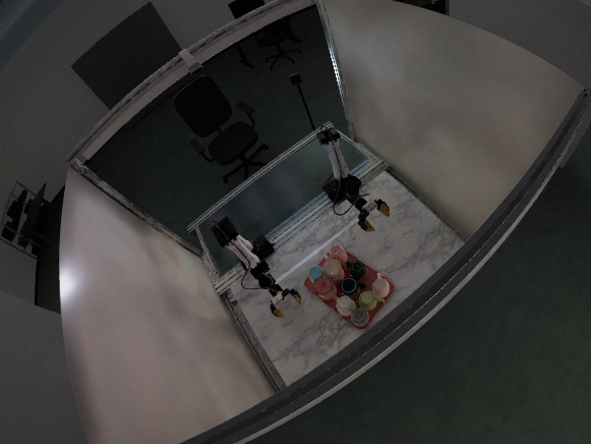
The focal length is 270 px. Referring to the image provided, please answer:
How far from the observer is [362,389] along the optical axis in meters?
1.649

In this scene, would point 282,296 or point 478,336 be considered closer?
point 282,296

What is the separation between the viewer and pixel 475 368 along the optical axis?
4.750 feet

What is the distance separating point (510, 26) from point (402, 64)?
0.959 m

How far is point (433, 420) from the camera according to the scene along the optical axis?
54.15 inches

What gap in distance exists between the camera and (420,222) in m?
1.295

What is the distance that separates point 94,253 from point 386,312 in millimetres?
1190

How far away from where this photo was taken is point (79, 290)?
545 mm

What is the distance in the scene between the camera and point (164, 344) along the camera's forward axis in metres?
0.739

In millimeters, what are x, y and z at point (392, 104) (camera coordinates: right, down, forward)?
(430, -529, 1093)

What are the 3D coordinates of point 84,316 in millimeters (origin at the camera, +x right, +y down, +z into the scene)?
(-526, 230, 509)

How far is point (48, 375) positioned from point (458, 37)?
2.327m

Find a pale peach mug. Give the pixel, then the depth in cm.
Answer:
(333,273), 119.6 cm

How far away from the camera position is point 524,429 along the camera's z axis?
1056 millimetres

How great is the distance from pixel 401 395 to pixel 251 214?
1616mm

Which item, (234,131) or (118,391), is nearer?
(118,391)

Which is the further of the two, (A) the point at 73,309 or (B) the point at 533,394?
(B) the point at 533,394

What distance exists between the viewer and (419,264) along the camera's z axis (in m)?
1.203
